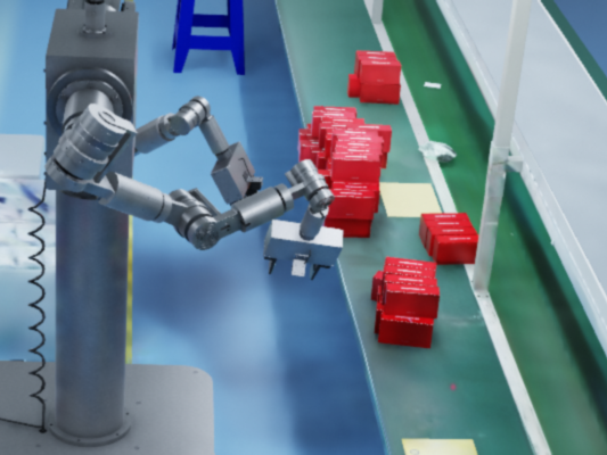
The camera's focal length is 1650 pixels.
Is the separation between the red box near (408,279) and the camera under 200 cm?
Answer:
no
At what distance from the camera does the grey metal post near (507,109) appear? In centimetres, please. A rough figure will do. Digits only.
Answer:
388
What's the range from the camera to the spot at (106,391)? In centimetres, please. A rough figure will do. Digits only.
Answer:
366
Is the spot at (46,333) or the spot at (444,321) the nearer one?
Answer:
spot at (444,321)
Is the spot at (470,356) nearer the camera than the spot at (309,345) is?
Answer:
yes
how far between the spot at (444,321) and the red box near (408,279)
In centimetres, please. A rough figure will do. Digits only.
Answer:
17
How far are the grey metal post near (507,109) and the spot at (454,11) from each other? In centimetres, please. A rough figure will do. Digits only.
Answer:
102
